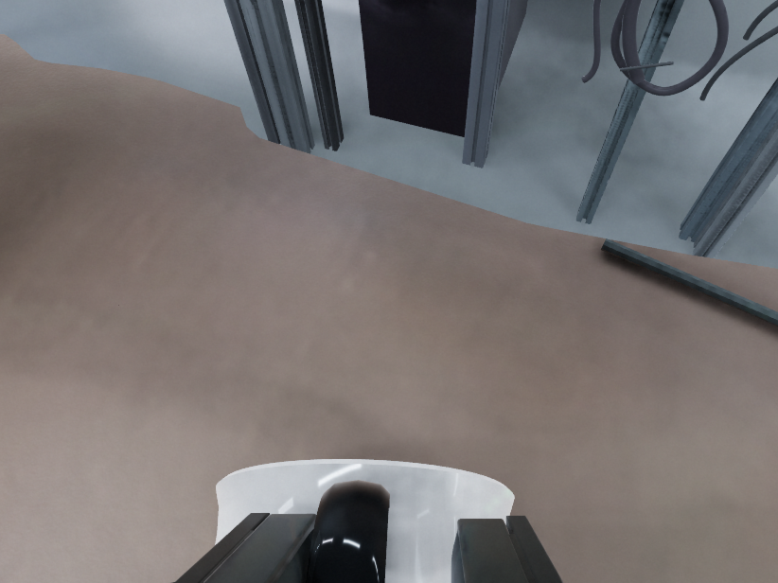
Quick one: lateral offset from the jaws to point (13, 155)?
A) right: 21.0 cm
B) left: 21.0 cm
B) left: 21.0 cm
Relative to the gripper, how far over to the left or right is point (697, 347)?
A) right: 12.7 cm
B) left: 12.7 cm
A) right: 12.7 cm
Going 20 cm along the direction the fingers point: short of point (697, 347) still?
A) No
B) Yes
A) No
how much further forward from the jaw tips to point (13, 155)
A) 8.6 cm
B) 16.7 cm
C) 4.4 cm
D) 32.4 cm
B) 16.7 cm
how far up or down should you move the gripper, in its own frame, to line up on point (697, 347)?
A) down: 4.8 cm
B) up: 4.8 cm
B) up: 4.8 cm
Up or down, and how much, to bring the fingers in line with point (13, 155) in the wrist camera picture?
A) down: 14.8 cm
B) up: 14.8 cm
B) up: 14.8 cm
